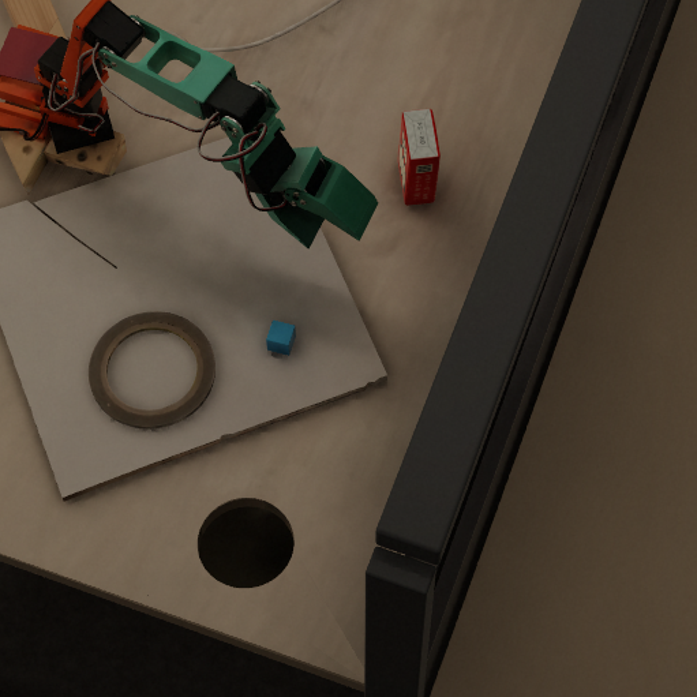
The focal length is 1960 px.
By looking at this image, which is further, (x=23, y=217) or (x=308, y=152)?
(x=23, y=217)

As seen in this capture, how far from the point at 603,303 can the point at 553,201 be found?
365mm

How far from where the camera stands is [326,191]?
1.559 m

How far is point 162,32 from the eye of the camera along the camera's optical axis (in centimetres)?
155.8

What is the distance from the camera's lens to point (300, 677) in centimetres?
230.5

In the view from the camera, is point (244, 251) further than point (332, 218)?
Yes

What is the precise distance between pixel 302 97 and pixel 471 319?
0.546m

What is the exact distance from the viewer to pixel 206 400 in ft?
5.413

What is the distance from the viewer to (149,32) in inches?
61.86

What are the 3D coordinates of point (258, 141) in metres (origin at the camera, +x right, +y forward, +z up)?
(-0.070, 1.511, 0.160)

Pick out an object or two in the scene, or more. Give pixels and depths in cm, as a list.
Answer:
- grey board (203, 213): 173.1 cm
- blue cube (280, 336): 165.4 cm

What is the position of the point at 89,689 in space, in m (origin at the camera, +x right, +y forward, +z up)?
(-0.305, 2.299, -0.401)

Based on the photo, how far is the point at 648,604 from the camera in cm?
157.7

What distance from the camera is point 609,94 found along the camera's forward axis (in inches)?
54.67

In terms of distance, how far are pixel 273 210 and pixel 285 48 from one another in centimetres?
31.0

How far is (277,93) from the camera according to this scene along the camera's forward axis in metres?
1.798

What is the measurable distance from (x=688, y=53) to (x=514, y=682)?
24.67 inches

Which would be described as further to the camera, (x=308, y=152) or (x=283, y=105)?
(x=283, y=105)
